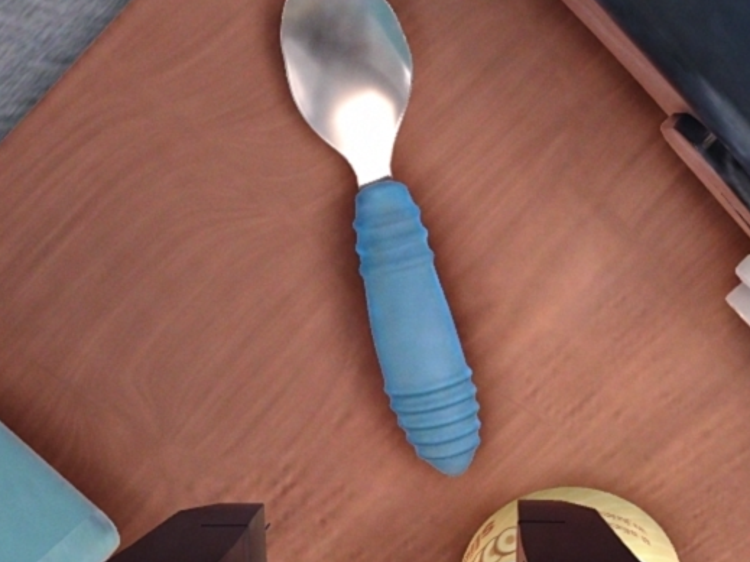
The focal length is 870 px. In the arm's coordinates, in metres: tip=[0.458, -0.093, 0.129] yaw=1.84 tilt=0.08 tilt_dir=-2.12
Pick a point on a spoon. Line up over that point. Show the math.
Spoon: pixel (359, 83)
Going straight down, the gripper lands at: (438, 373)
Offset right in the image ≈ -0.021 m
Offset up in the image ≈ 0.072 m
Image right, in the arm's axes = (cos(yaw), sin(yaw)) = (cos(1.84), sin(1.84)) = (-0.266, 0.964)
Image up, in the arm's axes = (-sin(yaw), cos(yaw)) = (-0.964, -0.266)
Move = offset right · image right + offset up · image up = -0.021 · (-0.266, 0.964) + 0.072 · (-0.964, -0.266) = (-0.064, -0.039) m
Target = tip + move = (0.458, -0.093) + (-0.064, -0.039) = (0.394, -0.132) m
Distance to move = √((-0.064)² + (-0.039)²) = 0.075 m
Lined up before moving (within 0.02 m)? 0.075 ≥ 0.02, so no
